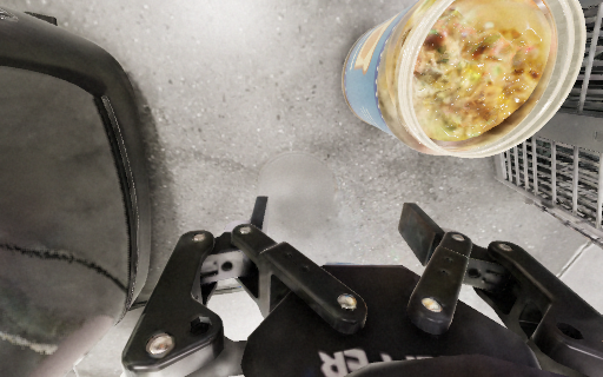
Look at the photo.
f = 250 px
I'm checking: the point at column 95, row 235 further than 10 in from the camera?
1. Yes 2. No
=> 2
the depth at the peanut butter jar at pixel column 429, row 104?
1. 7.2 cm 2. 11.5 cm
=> 2
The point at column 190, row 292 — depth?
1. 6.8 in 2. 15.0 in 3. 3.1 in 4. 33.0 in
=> 3
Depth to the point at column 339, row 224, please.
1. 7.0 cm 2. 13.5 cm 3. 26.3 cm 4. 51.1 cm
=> 3
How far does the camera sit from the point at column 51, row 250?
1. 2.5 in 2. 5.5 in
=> 2
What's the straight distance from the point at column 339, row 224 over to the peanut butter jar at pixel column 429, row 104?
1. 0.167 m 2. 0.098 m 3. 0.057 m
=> 1
